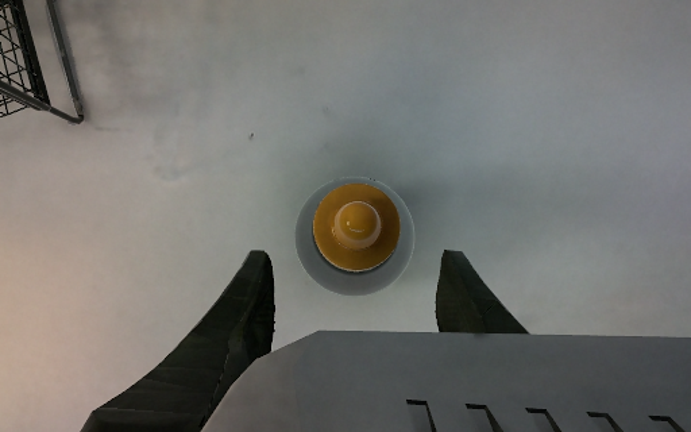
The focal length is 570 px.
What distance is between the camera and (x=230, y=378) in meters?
0.108

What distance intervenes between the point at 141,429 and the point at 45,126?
1.044 ft

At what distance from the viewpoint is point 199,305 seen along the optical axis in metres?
0.345

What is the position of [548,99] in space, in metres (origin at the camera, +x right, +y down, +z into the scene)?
(0.126, -0.073, 0.355)

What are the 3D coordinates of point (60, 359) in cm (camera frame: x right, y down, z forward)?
(-17.1, 8.6, 34.2)

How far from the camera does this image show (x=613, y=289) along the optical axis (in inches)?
13.58

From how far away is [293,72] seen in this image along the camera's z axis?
357mm

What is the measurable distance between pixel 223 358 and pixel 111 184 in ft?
0.885

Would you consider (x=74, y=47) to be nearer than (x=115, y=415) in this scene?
No

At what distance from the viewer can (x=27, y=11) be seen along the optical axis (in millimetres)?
361

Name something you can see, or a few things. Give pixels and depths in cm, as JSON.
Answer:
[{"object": "black wire rack", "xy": [62, 53], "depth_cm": 35.4}]

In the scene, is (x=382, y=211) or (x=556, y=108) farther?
(x=556, y=108)

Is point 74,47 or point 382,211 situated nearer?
point 382,211

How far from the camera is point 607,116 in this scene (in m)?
0.354

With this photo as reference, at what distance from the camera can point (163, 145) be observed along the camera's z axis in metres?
0.353

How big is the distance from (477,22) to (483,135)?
73 mm

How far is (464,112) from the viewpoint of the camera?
13.95 inches

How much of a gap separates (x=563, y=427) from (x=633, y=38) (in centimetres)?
39.2
